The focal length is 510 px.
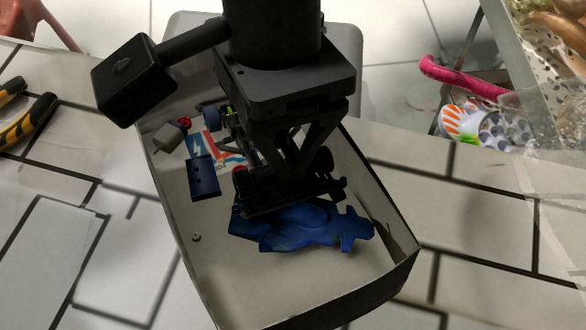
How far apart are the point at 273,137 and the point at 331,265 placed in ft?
0.358

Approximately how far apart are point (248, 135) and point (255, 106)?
0.031m

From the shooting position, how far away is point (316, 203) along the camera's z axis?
1.255 feet

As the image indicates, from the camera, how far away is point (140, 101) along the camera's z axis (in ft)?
0.925

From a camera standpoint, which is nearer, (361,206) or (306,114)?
(306,114)

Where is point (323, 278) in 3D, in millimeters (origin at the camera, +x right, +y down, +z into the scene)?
(21, 79, 359)

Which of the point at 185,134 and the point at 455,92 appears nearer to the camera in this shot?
the point at 185,134

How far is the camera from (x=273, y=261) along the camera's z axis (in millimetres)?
368

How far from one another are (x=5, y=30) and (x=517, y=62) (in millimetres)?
776

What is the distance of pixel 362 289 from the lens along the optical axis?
1.017 ft

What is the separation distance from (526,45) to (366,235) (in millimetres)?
490

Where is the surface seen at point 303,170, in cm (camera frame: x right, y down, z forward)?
(0.8, 0.4, 36.7)

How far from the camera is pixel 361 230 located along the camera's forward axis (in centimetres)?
36.7

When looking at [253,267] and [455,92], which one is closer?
[253,267]

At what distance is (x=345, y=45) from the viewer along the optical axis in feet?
3.847

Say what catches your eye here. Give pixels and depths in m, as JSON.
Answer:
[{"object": "small motor", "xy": [173, 135], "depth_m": 0.422}, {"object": "white basket rack", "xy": [465, 47], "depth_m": 0.868}]

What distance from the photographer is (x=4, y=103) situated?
1.517 ft

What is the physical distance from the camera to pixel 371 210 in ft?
1.249
